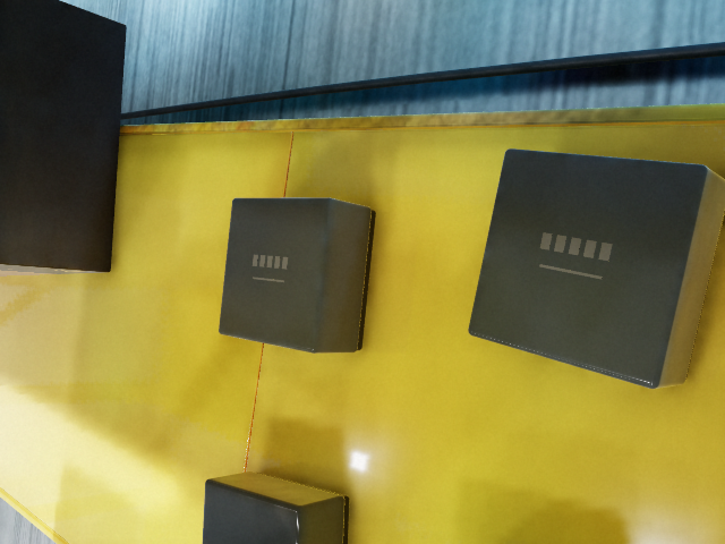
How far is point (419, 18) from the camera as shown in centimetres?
81.0

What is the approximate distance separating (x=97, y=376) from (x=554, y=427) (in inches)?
21.84

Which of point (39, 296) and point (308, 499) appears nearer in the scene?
point (308, 499)

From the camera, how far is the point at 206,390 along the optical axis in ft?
2.167

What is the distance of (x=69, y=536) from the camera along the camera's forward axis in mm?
808

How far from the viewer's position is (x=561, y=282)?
0.376 metres

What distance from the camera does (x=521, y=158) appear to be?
39.8cm

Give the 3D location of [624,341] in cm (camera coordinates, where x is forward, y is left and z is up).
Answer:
(35.2, -13.2, -3.5)

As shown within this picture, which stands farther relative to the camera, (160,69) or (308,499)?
(160,69)

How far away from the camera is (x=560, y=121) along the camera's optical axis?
0.445m

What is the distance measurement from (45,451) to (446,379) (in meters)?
0.605

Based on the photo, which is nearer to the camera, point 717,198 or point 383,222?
point 717,198

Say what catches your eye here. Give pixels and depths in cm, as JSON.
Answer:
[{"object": "dark grey box", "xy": [305, 288], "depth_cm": 50.4}]

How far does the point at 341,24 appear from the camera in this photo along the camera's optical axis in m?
0.894

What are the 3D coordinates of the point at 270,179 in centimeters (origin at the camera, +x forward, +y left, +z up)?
(62.3, 8.3, 8.3)

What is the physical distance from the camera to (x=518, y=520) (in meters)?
0.443

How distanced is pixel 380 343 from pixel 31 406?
58.7cm

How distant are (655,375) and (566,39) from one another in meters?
0.448
